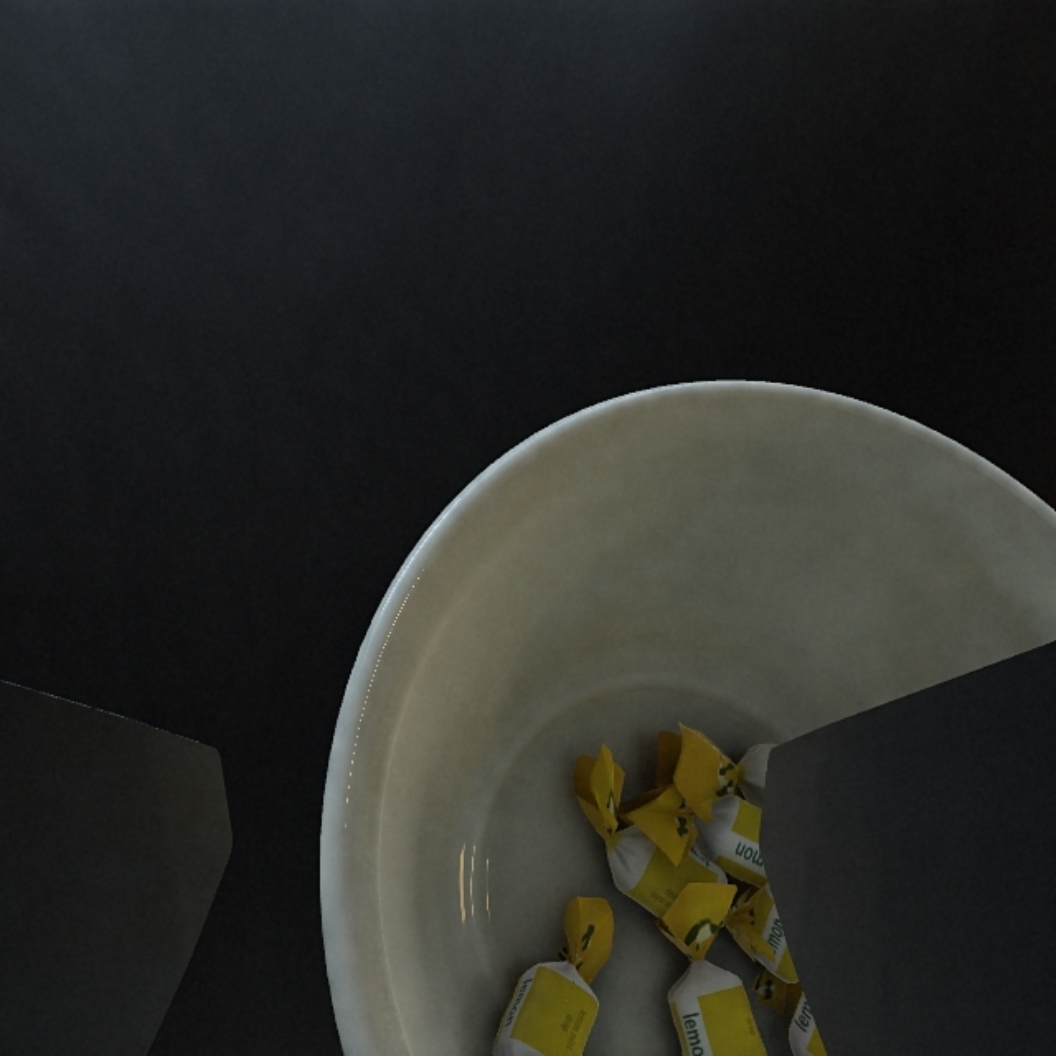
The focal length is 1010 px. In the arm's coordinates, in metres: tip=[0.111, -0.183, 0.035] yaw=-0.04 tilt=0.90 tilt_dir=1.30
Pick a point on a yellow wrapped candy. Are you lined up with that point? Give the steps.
Yellow wrapped candy: pixel (672, 824)
Where the gripper would land if lowered vertically: (380, 874)
Gap right in the picture ≈ 0.063 m
Gap up in the picture ≈ 0.016 m
Picture right, in the arm's axes = (cos(yaw), sin(yaw)) = (cos(-0.04), sin(-0.04)) = (0.999, -0.040)
Picture up, in the arm's axes = (-sin(yaw), cos(yaw)) = (0.040, 0.999)
Move = gap right × picture right + gap up × picture up = 0.063 × (0.999, -0.040) + 0.016 × (0.040, 0.999) = (0.064, 0.013) m
Target = tip + move = (0.111, -0.183) + (0.064, 0.013) = (0.175, -0.170) m
Length of the move = √(0.064² + 0.013²) = 0.065 m
Lined up (within 0.02 m)? 0.065 ≥ 0.02, so no
